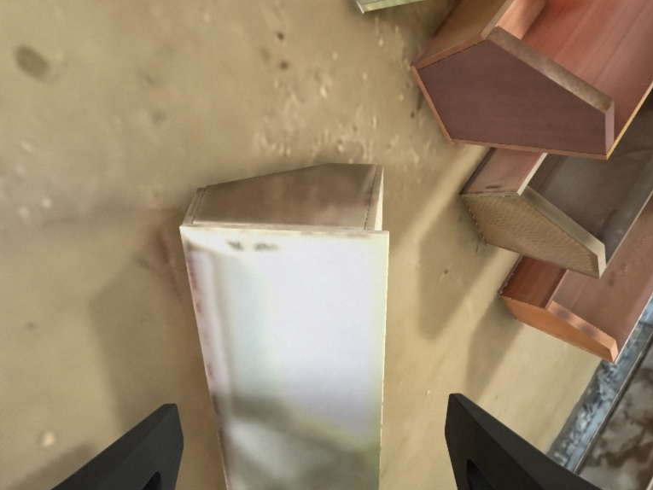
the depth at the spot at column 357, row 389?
Somewhere near 9.5 centimeters.
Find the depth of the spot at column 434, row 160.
It's 17.5 centimeters away.
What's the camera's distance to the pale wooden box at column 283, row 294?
It's roughly 8.8 centimeters from the lens.
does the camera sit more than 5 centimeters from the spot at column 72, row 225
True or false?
True
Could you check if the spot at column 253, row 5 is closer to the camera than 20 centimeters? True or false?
True
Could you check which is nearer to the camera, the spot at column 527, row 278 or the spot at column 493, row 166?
It looks like the spot at column 493, row 166 is nearer.
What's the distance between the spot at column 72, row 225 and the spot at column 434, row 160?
13.7 centimeters or so.
